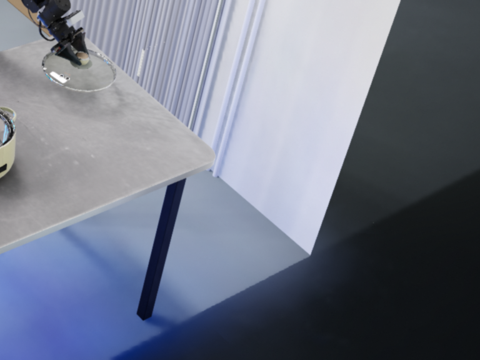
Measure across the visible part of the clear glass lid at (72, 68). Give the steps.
Real span: about 23.6 cm
Edge pixels: (41, 64), (116, 76)
Span in pixels = sqrt((116 - 41)^2 + (76 - 64)^2) = 76 px
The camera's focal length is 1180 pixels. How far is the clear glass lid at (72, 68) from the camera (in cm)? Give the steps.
Distance = focal length * real span / span in pixels = 1180 * 23.6 / 76 = 366.4 cm
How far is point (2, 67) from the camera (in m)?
3.789
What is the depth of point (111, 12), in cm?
498.1
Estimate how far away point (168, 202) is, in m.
3.795
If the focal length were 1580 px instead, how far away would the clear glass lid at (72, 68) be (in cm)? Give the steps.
Distance = focal length * real span / span in pixels = 1580 * 23.6 / 76 = 490.6 cm
